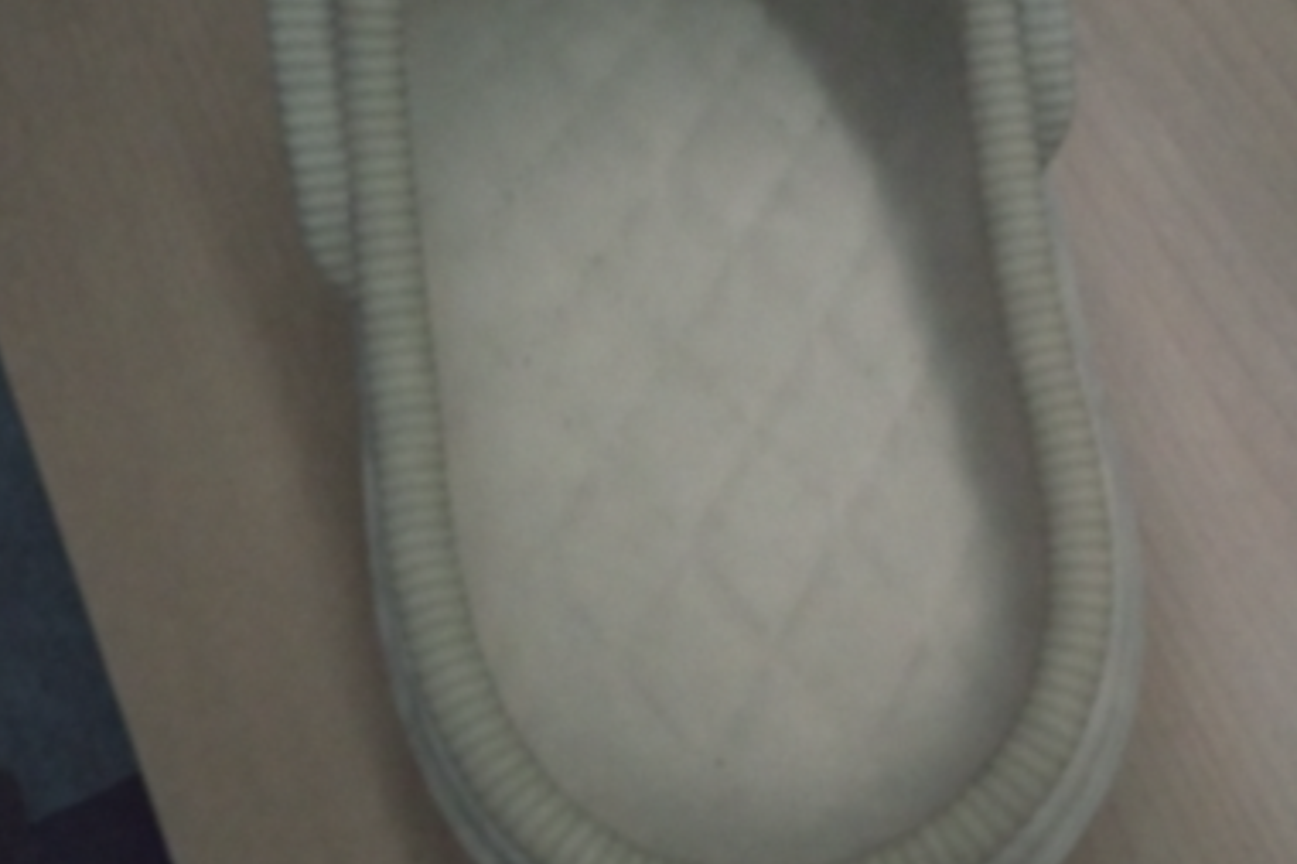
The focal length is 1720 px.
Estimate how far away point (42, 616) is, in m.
0.876
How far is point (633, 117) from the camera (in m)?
0.227
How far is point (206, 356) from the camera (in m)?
0.249
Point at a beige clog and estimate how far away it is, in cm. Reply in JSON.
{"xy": [643, 298], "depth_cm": 21.4}
